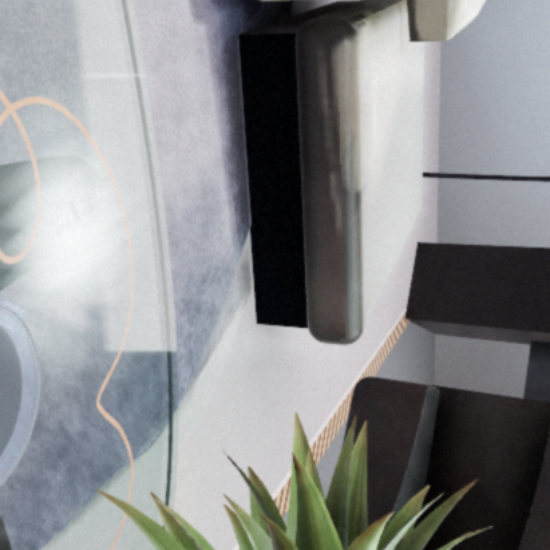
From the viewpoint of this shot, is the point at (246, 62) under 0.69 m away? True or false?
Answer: False
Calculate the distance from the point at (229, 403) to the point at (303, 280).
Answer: Roughly 0.32 m
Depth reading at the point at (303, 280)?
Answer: Roughly 1.86 m
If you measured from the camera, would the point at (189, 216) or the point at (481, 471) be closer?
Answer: The point at (481, 471)
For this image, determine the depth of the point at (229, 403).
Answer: Roughly 1.81 m
